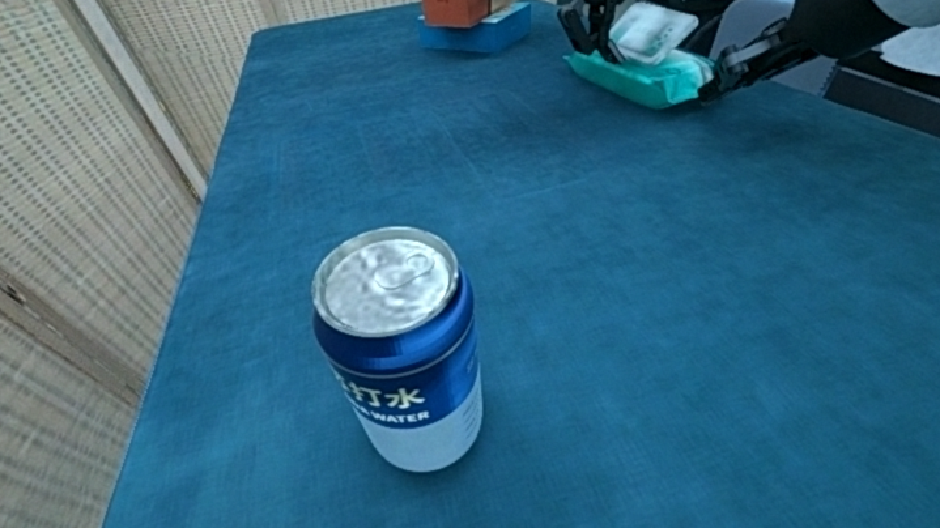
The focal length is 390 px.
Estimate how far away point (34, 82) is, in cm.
74.3
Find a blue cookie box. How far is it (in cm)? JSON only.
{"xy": [510, 26], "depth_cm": 69.8}
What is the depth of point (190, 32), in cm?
128.6
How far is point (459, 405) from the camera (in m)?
0.166
